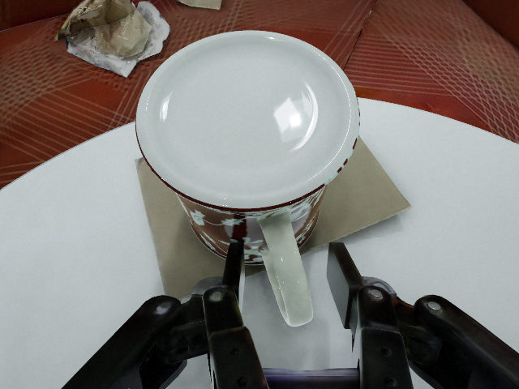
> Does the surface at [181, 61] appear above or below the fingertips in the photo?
Above.
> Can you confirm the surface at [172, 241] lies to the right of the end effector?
No.
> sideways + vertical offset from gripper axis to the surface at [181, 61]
Left by 4.9 centimeters and up by 9.5 centimeters.
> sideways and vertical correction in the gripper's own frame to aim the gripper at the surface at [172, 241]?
Left by 7.0 centimeters and down by 1.1 centimeters.
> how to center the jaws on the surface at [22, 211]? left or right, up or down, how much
Left by 17.6 centimeters and up by 0.3 centimeters.
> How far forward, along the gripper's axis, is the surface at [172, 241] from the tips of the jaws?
Roughly 3.4 centimeters.
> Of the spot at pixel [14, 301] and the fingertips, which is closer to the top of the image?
The fingertips.
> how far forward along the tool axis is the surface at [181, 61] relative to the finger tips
Roughly 1.0 centimeters.
